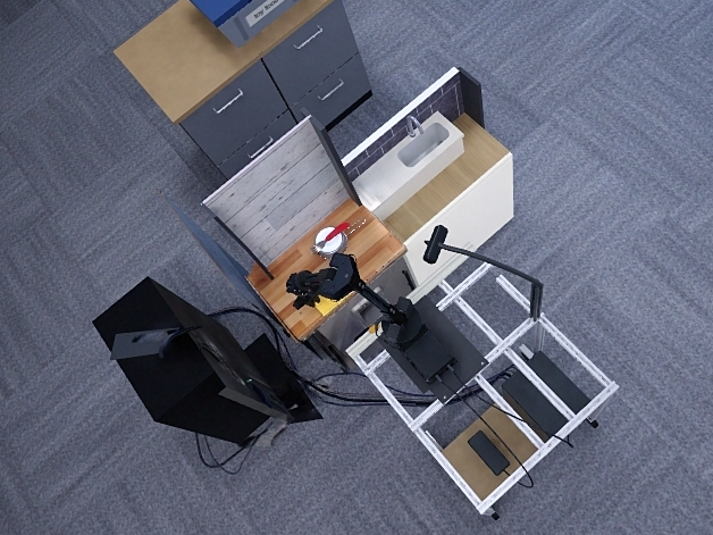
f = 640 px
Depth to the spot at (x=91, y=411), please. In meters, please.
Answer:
about 2.55 m
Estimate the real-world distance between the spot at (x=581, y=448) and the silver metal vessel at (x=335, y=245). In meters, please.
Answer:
about 1.06 m
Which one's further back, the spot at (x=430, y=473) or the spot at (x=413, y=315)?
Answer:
the spot at (x=430, y=473)
